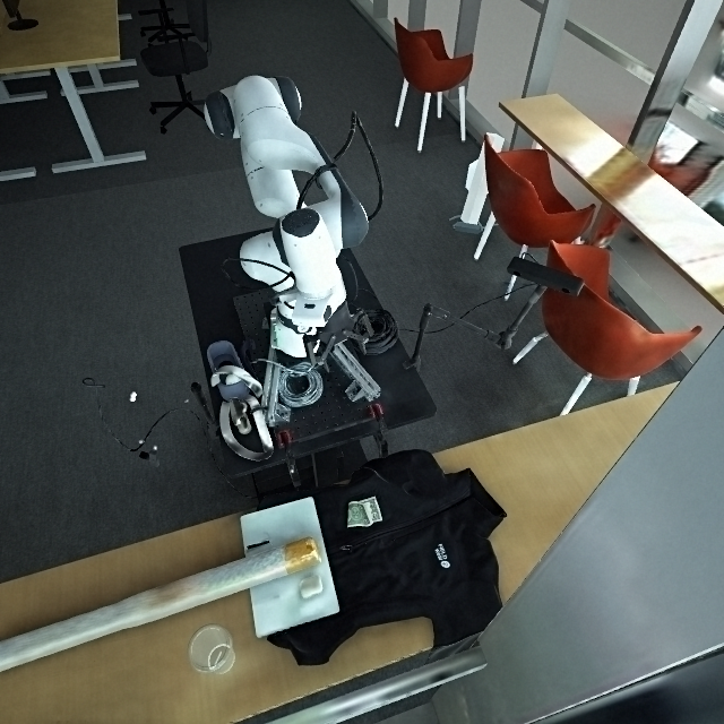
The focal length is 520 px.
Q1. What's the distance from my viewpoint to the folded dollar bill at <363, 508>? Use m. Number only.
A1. 1.36

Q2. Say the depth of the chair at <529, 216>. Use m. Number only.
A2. 2.49

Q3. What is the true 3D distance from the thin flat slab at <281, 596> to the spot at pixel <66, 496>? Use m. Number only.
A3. 1.40

